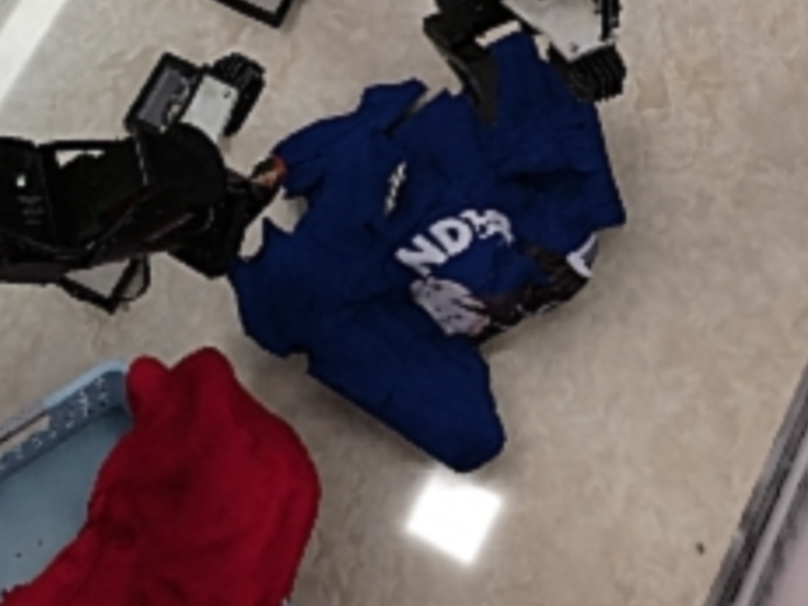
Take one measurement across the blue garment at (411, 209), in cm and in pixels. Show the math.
Real size ≈ 25.5 cm
Edges: (282, 140), (573, 297)
Size in pixels = √((573 - 282)² + (297 - 140)²) = 331 px
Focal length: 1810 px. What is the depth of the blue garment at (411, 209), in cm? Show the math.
Distance = focal length × real size / size in pixels = 1810 × 25.5 / 331 = 139.4 cm
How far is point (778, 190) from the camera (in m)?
1.433
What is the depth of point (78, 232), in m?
1.130
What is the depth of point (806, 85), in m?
1.468
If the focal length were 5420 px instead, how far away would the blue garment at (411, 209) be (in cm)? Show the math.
Distance = focal length × real size / size in pixels = 5420 × 25.5 / 331 = 417.6 cm
